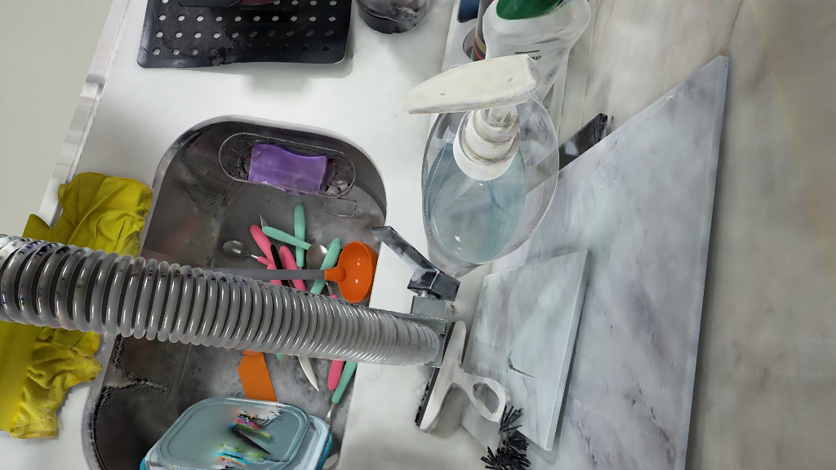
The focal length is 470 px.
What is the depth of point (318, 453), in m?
0.658
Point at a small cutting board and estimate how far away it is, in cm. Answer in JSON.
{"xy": [521, 298], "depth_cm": 43.5}
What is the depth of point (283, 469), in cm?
61.5
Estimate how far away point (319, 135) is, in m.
0.666
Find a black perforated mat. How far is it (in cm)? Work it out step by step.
Position in the image: (322, 24)
Edges: (141, 33), (348, 33)
Size in pixels = 348 − 141 = 207 px
Physical size ≈ 29.7 cm
Distance = focal length × physical size / size in pixels = 470 × 29.7 / 207 = 67.4 cm
